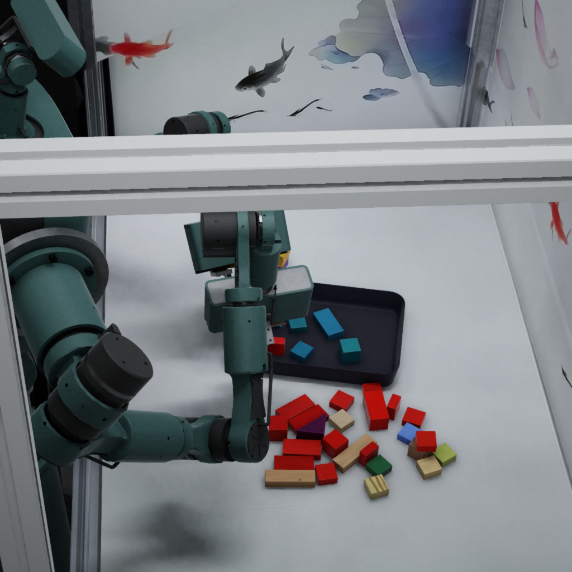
From the viewpoint of this photo, the dark green block at column 381, row 463 is 2.03 metres away.
Relative to the camera, the small blue block at column 302, row 351 sits at a depth of 2.18 metres.
The spot at pixel column 304, row 285 is at a depth of 1.94 metres.
